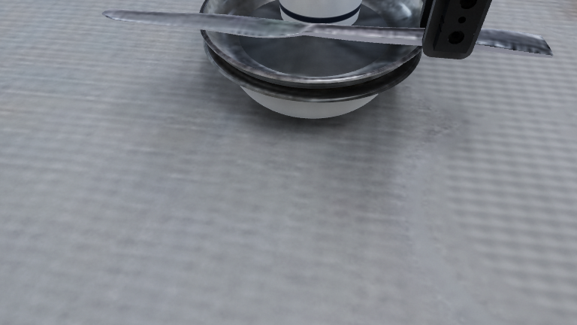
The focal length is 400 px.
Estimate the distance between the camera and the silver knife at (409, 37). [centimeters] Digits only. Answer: 18.9
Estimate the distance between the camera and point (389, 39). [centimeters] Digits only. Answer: 19.1
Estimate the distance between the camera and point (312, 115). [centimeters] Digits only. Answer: 23.7
